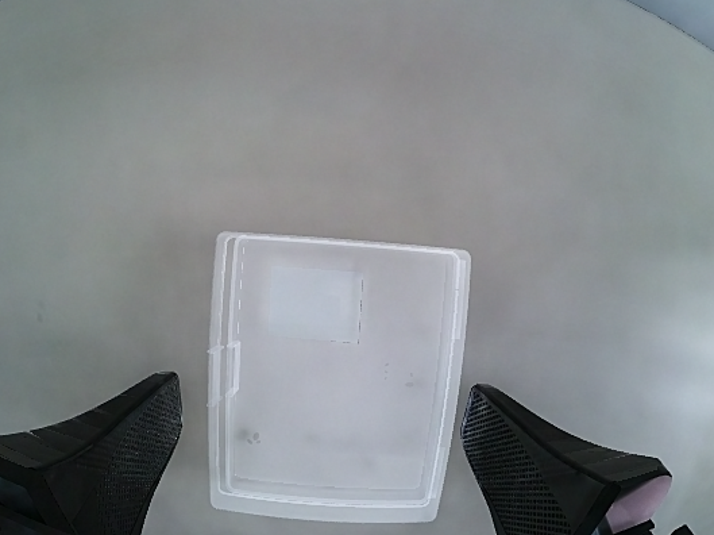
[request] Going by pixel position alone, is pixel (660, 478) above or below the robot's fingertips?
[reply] below
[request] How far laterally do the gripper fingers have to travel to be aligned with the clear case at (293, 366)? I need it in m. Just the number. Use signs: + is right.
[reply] -0.010
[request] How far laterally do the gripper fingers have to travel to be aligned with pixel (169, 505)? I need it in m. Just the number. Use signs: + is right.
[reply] -0.078
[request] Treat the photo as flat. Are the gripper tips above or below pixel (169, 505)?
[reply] above
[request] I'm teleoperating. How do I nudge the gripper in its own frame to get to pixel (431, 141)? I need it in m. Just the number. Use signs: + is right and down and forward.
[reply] [0.047, -0.087, 0.067]
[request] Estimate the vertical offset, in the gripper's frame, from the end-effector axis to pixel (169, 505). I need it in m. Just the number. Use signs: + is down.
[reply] 0.078
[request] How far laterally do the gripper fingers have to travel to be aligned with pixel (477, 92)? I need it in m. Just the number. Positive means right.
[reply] 0.073
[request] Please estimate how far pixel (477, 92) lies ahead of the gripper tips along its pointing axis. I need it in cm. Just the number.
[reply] 7.5
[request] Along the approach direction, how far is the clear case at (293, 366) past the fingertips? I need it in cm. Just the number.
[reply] 1.2
